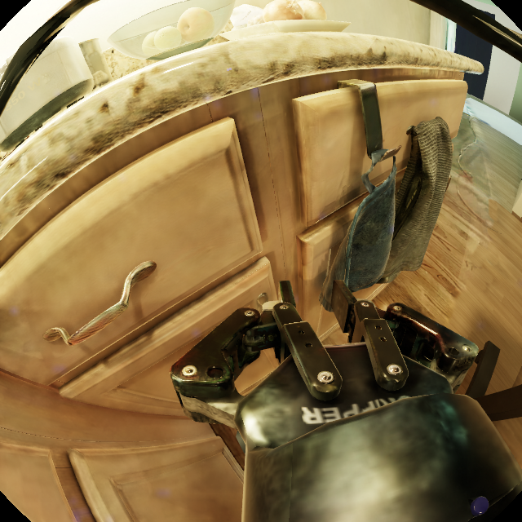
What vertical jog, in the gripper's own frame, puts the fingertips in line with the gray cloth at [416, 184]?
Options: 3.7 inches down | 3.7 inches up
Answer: 3.7 inches up
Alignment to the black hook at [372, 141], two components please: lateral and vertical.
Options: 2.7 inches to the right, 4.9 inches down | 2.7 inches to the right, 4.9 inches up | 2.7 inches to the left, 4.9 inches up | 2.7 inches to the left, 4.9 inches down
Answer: 2.7 inches to the right, 4.9 inches up
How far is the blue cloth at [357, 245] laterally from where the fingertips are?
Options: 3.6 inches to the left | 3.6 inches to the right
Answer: 3.6 inches to the right
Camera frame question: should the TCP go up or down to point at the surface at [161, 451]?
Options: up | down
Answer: down
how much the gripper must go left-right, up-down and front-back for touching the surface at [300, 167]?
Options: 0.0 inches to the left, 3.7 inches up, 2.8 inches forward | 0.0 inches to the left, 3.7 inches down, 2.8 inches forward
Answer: 0.0 inches to the left, 3.7 inches up, 2.8 inches forward
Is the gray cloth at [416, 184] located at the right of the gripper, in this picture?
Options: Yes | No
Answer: Yes
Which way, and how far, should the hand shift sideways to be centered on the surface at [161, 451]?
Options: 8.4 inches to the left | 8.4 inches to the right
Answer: 8.4 inches to the left
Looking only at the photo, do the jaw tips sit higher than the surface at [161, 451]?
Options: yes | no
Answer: yes
